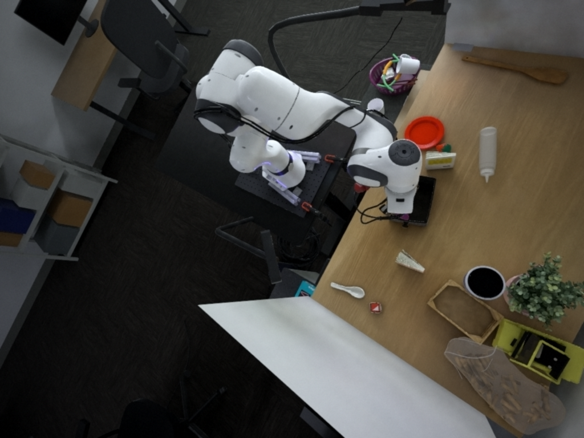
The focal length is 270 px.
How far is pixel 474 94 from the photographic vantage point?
1.023 metres

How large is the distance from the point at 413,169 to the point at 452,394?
72.6 cm

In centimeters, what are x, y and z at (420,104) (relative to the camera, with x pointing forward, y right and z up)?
(110.0, 51.5, 45.8)

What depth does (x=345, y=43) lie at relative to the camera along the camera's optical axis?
2.259m

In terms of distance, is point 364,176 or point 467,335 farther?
point 467,335

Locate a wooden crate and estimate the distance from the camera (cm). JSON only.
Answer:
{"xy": [448, 304], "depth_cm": 91.1}

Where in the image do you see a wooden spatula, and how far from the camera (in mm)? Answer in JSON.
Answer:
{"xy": [540, 73], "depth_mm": 939}

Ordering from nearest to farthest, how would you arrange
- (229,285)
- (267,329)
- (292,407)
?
(267,329)
(292,407)
(229,285)

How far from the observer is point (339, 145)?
127.0 centimetres

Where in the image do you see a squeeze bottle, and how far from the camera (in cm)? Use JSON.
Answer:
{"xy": [486, 162], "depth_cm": 91.6}

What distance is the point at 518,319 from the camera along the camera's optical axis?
0.832m

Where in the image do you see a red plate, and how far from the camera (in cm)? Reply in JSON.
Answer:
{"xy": [424, 140], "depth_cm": 106.0}

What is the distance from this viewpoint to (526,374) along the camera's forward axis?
2.619 ft

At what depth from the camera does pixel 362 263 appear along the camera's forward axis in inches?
41.77

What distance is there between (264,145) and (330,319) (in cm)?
65.9

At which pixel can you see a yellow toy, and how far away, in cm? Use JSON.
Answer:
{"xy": [512, 340], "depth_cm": 76.3}

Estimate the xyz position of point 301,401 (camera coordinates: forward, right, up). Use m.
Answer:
(1.790, 0.061, -1.190)

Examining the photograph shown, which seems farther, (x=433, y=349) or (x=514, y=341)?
(x=433, y=349)

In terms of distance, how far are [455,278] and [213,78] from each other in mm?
938

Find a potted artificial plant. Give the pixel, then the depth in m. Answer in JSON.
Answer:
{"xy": [530, 289], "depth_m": 0.717}

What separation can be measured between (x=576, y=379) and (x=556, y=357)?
6.3cm

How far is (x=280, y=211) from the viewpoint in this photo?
4.348 feet

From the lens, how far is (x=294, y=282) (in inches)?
54.51
